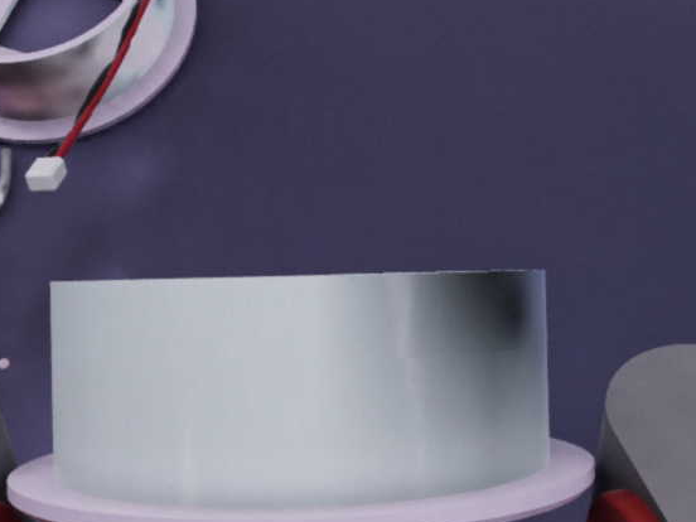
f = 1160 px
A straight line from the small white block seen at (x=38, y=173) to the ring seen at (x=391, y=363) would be 7cm long.
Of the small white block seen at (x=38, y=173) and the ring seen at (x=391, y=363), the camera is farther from the small white block.
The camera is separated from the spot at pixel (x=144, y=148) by 22cm.
